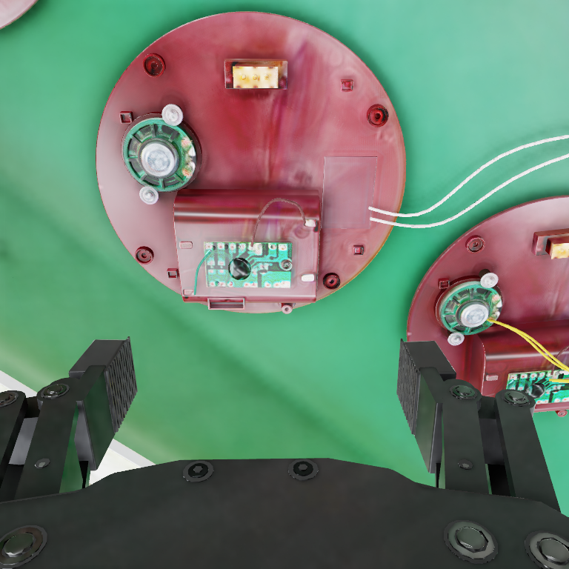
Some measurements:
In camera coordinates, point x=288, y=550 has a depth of 64 mm.
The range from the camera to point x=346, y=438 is 290 mm.
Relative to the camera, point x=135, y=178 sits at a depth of 196 mm.
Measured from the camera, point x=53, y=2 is 176 mm away.
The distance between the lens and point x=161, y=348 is 255 mm.
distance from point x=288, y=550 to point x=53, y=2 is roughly 193 mm
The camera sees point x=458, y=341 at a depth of 237 mm.
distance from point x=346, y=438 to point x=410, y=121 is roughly 181 mm
